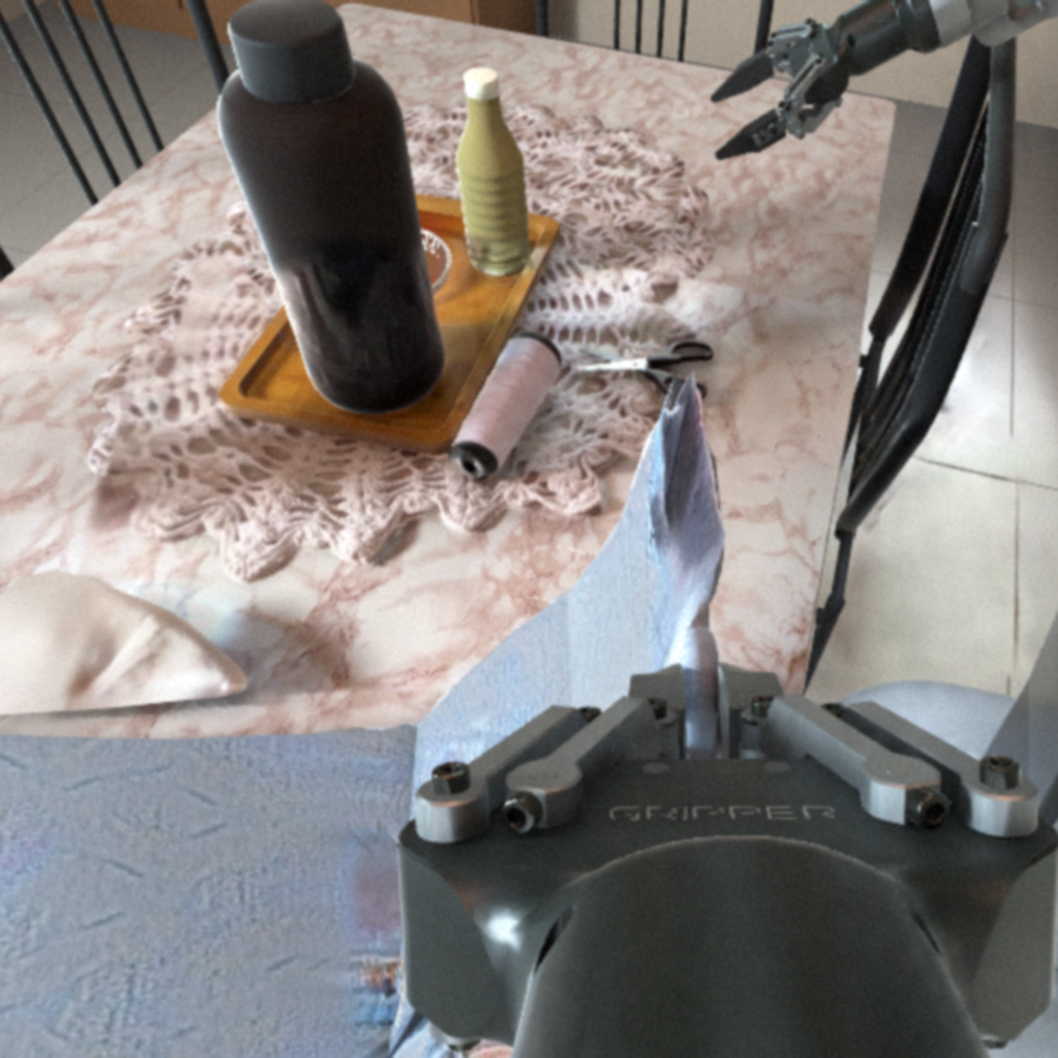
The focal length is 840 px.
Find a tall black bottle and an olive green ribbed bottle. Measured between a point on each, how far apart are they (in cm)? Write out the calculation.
Tall black bottle: at (316, 182), depth: about 52.8 cm
Olive green ribbed bottle: at (491, 193), depth: about 74.7 cm
Offset across the image: about 10.5 cm
Depth offset = 74.7 - 52.8 = 21.9 cm
Straight-line distance = sqrt(offset across the image^2 + depth offset^2) = sqrt(10.5^2 + 21.9^2) = 24.3 cm
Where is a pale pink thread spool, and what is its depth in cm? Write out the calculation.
Position in the image: (531, 353)
Opposite edges: (481, 389), (530, 419)
Apparent size = sqrt((530 - 481)^2 + (419 - 389)^2) = 57 px
Actual size: about 4.6 cm
Depth = focal length * actual size / apparent size = 840 * 4.6 / 57 = 67.8 cm
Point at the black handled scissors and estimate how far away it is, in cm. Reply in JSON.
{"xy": [623, 364], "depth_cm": 75.9}
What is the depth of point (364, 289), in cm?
59.8
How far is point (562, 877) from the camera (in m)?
0.106
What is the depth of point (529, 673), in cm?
44.8
